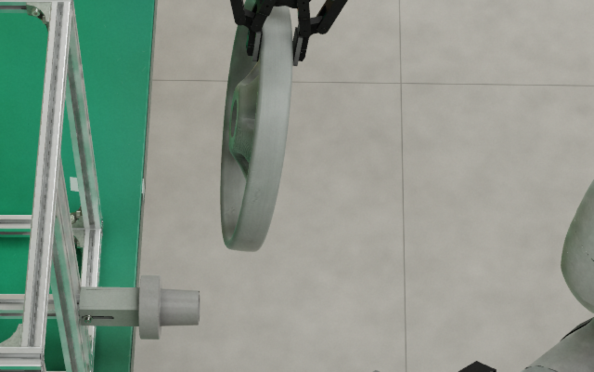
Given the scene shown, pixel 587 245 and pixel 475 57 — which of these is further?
pixel 475 57

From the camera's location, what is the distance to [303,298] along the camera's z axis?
340.0 cm

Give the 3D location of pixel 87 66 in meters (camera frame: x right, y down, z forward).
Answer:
(-0.262, -0.149, 2.629)

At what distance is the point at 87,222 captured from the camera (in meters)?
2.455

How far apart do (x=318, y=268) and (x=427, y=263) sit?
0.583 ft

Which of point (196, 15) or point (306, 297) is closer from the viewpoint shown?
point (306, 297)

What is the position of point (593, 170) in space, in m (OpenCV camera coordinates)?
(0.500, -0.026, 3.544)

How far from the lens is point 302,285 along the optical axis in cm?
341.3

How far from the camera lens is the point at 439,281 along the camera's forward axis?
11.216ft

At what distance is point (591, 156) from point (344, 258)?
0.468m

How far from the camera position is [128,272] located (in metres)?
2.457

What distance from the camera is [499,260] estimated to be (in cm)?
344.1

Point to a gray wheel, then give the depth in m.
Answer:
(264, 103), 2.227 m

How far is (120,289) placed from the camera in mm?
2217

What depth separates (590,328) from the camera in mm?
1978

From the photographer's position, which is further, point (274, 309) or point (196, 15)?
point (196, 15)

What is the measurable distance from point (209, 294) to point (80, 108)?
3.828ft

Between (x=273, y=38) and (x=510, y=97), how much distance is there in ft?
4.694
